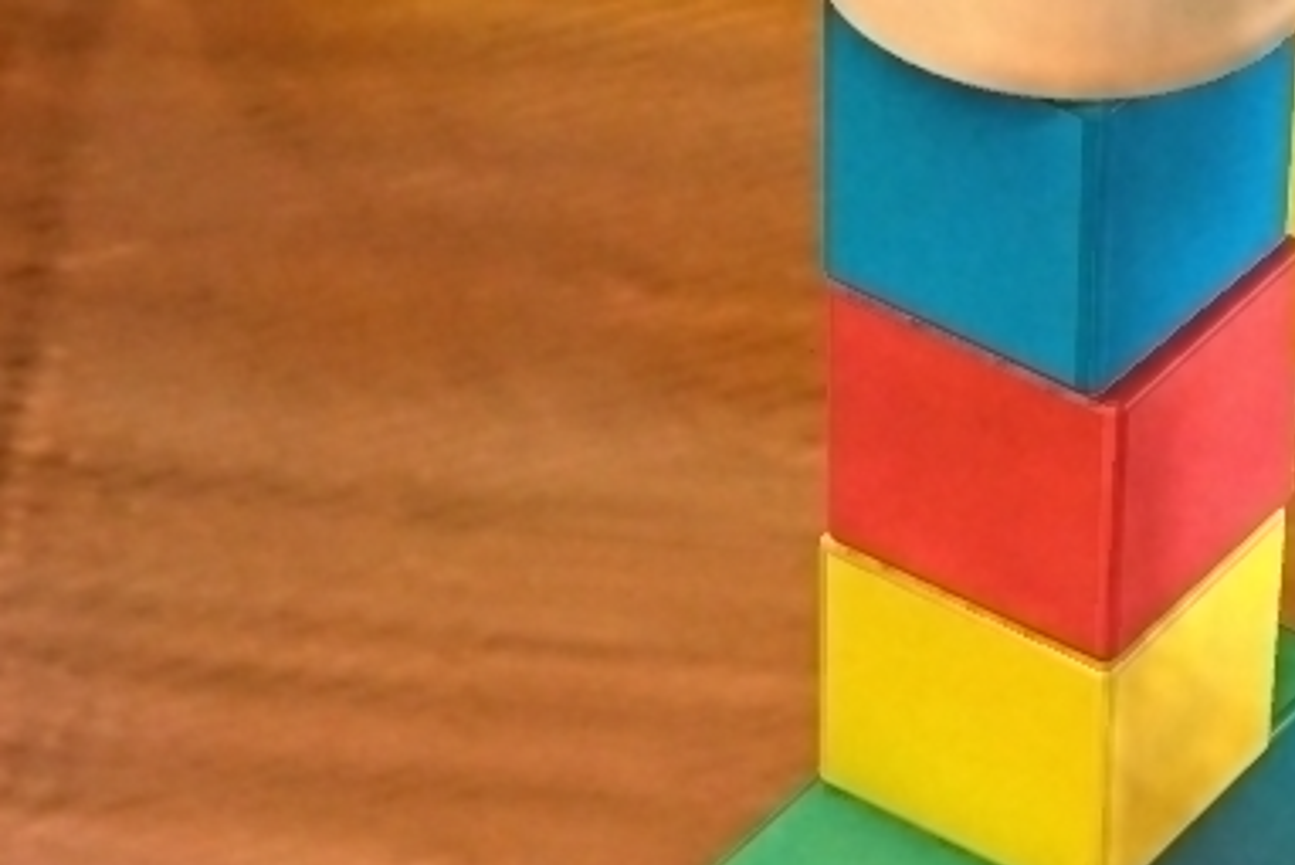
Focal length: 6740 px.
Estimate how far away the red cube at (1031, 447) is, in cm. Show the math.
Real size ≈ 4.1 cm
Edge pixels: (827, 447), (1294, 447)
Apparent size = 1294 − 827 = 467 px
Depth = focal length × real size ÷ apparent size = 6740 × 4.1 ÷ 467 = 59.2 cm
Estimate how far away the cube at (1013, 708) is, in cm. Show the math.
Real size ≈ 4.1 cm
Edge pixels: (820, 708), (1271, 708)
Apparent size = 1271 − 820 = 451 px
Depth = focal length × real size ÷ apparent size = 6740 × 4.1 ÷ 451 = 61.3 cm
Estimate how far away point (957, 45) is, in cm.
53.6
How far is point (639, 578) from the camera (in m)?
0.678
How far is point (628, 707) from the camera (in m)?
0.663
